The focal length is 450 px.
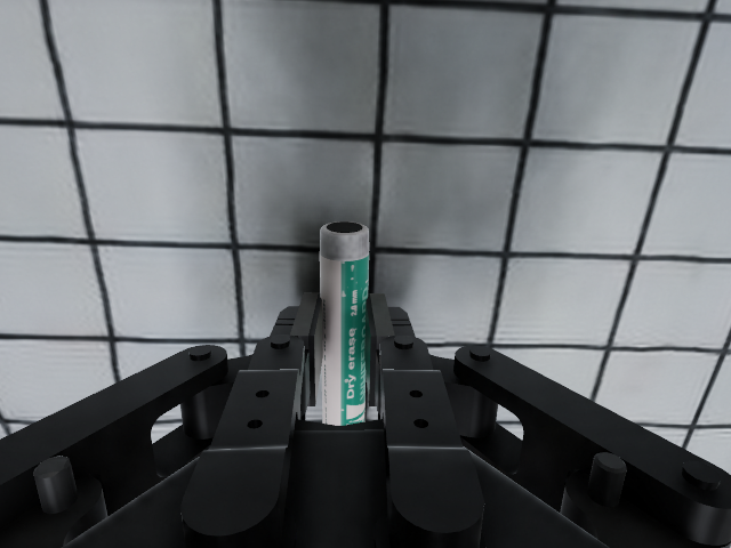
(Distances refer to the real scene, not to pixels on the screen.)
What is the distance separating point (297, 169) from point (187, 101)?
0.127 feet

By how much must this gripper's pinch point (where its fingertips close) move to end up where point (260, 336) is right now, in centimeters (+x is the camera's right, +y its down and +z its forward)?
(-3.3, 0.6, 2.0)

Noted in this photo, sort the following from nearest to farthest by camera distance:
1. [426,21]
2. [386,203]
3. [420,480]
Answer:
[420,480] → [426,21] → [386,203]

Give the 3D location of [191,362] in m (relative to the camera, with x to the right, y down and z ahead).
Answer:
(-0.040, 0.020, 0.105)

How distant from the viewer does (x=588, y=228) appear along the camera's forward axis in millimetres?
160

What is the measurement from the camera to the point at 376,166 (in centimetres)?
14.9

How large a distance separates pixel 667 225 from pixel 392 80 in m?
0.110

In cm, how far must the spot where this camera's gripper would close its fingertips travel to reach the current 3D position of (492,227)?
6.2

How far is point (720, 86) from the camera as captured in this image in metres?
0.143

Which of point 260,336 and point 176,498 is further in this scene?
point 260,336

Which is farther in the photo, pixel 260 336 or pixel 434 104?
pixel 260 336

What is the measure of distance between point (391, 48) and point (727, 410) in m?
0.203

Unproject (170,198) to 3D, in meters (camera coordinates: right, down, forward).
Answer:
(-0.065, -0.025, 0.152)

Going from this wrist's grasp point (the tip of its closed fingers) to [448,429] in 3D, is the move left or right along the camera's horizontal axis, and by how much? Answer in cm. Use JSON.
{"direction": "right", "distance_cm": 2.1}

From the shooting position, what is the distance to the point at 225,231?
157 millimetres

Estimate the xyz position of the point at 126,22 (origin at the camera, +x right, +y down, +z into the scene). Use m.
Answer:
(-0.069, -0.073, 0.131)

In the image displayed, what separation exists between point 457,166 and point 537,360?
86mm

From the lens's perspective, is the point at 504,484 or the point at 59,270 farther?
the point at 59,270

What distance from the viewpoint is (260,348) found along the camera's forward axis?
0.112 m

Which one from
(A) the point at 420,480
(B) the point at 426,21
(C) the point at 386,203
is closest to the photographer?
(A) the point at 420,480

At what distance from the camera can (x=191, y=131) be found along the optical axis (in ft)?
0.472

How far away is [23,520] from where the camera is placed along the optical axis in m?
0.072

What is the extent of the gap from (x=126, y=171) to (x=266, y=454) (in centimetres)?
12.0

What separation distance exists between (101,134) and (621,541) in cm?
16.6

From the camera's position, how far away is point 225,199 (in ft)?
0.500

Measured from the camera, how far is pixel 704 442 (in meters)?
0.201

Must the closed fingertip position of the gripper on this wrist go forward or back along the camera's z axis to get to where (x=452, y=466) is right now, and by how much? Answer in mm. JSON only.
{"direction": "back", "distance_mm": 90}
